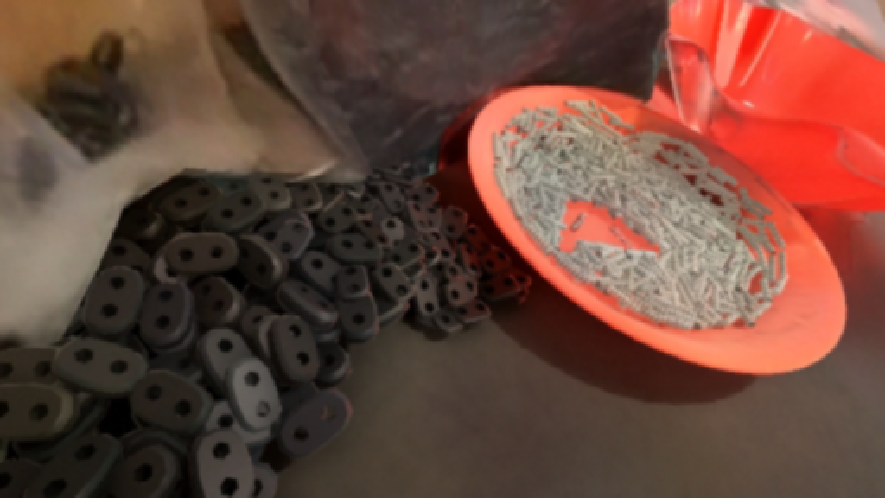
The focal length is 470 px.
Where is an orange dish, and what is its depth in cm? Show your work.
Pixel: (789, 325)
Edges: (480, 113), (832, 347)
Apparent size = √((832 - 480)² + (347 - 113)²) = 423 px
Real size ≈ 19.1 cm
Depth = focal length × real size / apparent size = 470 × 19.1 / 423 = 21.2 cm
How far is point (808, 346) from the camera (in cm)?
19.8
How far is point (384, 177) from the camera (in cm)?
21.9
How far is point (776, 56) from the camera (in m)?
0.400
